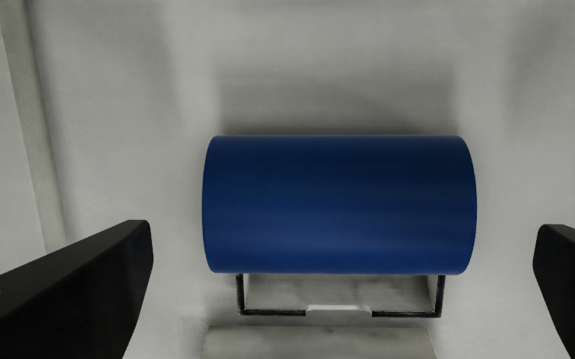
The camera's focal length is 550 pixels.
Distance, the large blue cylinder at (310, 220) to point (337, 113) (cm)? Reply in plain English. The large blue cylinder at (310, 220) and point (337, 113) are 3.7 cm apart.
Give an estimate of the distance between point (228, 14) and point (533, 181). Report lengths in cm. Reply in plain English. Taking depth into account, point (228, 14) and point (533, 181) are 9.0 cm apart.
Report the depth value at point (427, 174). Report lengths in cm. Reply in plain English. The image puts point (427, 174) at a depth of 11.5 cm.
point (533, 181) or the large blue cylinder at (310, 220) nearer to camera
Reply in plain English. Out of point (533, 181) and the large blue cylinder at (310, 220), closest to the camera is the large blue cylinder at (310, 220).
